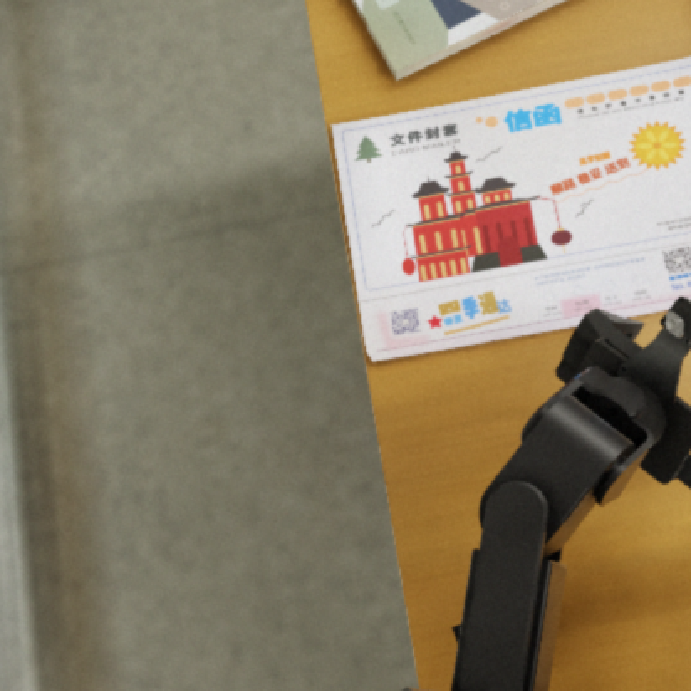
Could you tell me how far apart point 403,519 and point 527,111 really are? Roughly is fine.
~0.4m.
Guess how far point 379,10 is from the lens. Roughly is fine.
~1.8m.
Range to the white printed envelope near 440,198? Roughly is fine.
~1.7m.
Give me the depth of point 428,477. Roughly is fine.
~1.6m.
